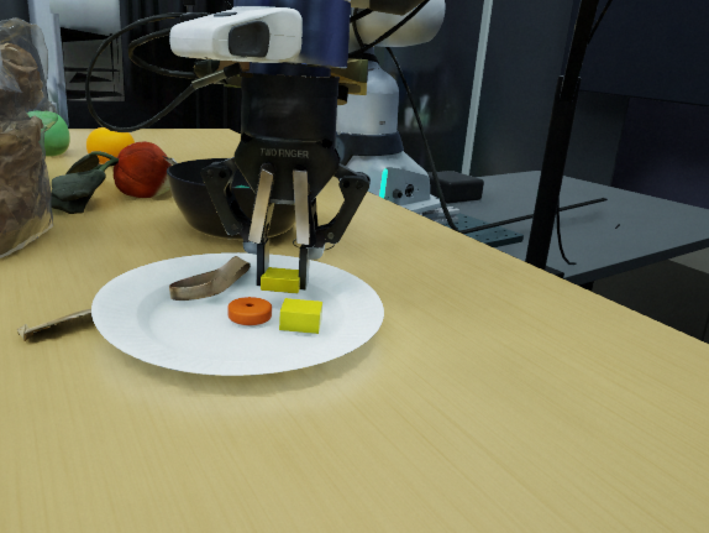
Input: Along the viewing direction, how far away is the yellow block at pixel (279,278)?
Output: Maybe 0.509 metres.
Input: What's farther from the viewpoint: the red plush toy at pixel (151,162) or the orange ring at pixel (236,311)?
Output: The red plush toy lies farther out.
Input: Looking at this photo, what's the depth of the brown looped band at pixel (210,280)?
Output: The depth is 0.542 metres.
